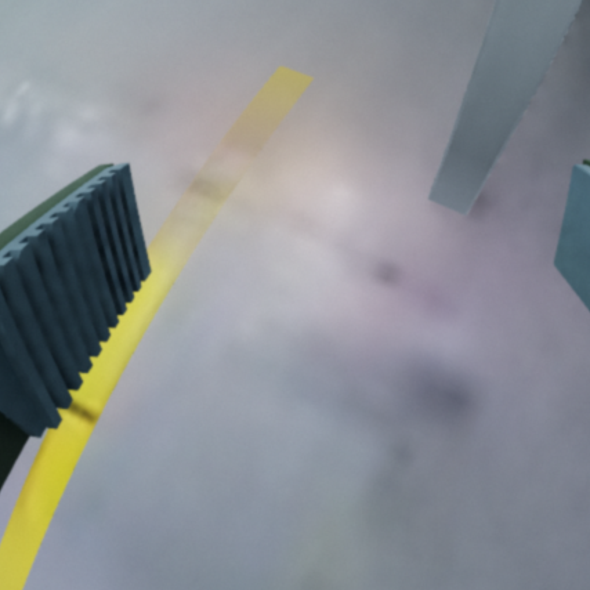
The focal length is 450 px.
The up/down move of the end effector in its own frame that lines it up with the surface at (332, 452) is 285 millimetres down.
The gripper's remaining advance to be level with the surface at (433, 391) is 198 millimetres.
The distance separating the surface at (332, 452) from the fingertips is 327 millimetres.
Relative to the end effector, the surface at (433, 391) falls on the right.
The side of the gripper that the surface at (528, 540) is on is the right.
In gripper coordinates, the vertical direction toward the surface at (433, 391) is down.
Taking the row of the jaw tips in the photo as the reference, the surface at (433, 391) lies below it.
